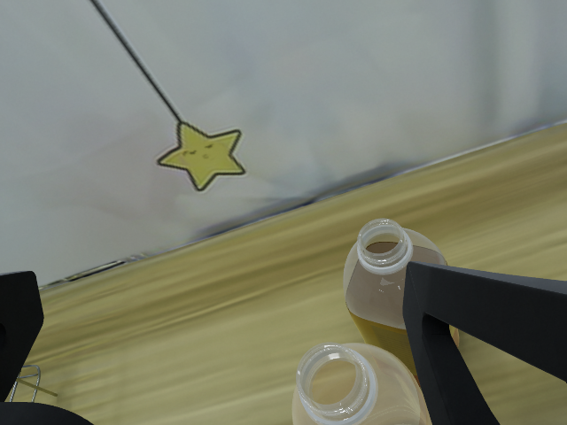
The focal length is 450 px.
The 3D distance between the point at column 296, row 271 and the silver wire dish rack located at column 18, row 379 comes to 275 mm.
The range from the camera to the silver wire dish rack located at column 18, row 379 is 415 mm.
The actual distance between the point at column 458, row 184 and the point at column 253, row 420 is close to 293 mm.
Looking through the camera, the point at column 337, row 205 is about 491 mm away.
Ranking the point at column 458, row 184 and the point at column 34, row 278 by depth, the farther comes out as the point at column 458, row 184.
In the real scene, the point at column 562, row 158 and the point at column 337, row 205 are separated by 219 mm, point to point.
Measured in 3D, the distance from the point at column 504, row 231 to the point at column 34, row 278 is 394 mm.
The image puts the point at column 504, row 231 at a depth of 407 mm.
